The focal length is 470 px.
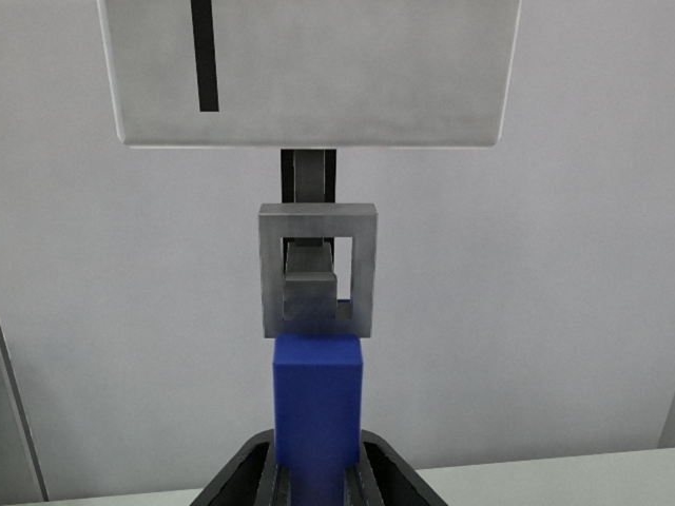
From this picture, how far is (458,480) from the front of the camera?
0.29 m

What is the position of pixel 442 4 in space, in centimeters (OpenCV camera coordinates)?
(1.5, -3.5, 6.8)

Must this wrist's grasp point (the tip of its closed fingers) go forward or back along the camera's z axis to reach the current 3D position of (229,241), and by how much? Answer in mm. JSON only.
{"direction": "forward", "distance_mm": 132}

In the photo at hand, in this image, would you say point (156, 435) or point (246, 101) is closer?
point (246, 101)

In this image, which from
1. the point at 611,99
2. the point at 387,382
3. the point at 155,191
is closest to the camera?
the point at 155,191

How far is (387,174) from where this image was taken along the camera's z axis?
0.24 metres

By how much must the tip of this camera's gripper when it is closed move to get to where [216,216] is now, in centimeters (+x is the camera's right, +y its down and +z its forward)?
(-5.5, -6.2, 12.6)

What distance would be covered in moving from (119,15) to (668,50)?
0.905 ft

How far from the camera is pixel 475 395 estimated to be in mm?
305

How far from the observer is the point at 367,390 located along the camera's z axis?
0.29 m

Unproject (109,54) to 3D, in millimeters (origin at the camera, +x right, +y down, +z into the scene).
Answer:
(-34, -30, 69)

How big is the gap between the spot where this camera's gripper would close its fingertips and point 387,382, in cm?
19.0

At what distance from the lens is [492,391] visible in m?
0.31

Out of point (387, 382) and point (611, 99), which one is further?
point (387, 382)

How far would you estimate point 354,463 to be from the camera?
3.28 inches

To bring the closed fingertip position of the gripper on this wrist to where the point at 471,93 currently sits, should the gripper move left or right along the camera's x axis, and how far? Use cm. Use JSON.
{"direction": "right", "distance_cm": 2.5}

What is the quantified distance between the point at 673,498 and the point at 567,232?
0.17 meters

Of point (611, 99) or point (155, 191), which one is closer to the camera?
point (155, 191)

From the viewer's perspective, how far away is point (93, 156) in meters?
0.21

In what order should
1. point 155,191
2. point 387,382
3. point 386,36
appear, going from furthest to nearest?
point 387,382 → point 155,191 → point 386,36

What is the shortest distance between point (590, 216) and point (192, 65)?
261 millimetres

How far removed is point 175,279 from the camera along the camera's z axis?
0.24 meters

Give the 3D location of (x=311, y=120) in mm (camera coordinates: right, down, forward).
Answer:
(-4, -21, 73)

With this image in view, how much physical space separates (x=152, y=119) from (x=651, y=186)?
28.7cm

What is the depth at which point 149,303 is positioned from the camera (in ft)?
0.79
